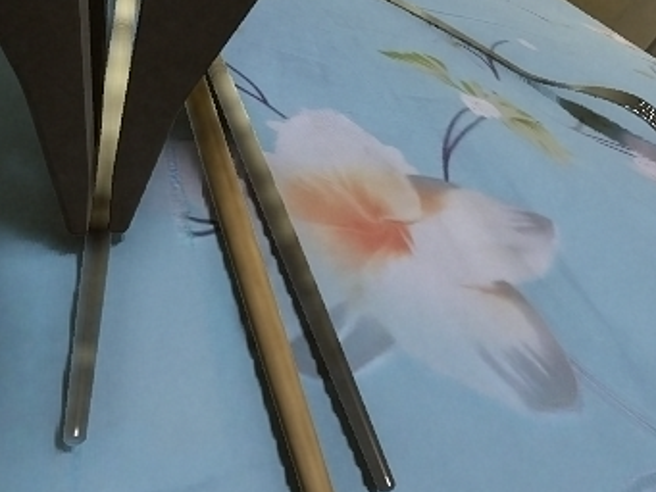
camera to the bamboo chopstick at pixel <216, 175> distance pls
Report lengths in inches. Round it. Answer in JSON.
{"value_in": 4}

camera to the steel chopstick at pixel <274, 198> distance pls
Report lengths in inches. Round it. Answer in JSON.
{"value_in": 5}

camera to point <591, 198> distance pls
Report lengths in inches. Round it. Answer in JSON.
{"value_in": 7}

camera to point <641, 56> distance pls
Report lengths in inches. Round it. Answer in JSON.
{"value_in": 15}

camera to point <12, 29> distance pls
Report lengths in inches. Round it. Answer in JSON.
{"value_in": 2}

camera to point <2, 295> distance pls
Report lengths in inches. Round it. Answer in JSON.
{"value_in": 3}

